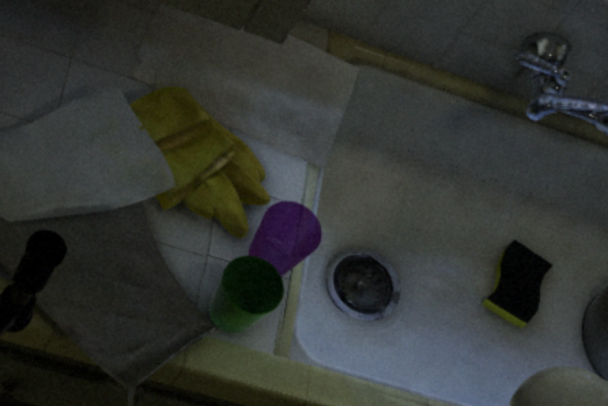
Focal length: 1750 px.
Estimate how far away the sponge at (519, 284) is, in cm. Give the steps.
Physical span ≈ 6.8 cm
Opposite edges: (496, 275), (539, 292)
Apparent span = √((539 − 496)² + (292 − 275)²) = 46 px
Depth = focal length × physical span ÷ apparent span = 1750 × 6.8 ÷ 46 = 258.7 cm
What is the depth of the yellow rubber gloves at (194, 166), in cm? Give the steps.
Physical span ≈ 19.0 cm
Opposite edges: (132, 110), (246, 213)
Apparent span = √((246 − 132)² + (213 − 110)²) = 154 px
Depth = focal length × physical span ÷ apparent span = 1750 × 19.0 ÷ 154 = 215.9 cm
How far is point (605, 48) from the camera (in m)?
2.40
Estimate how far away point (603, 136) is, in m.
2.56
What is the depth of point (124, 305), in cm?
204.5
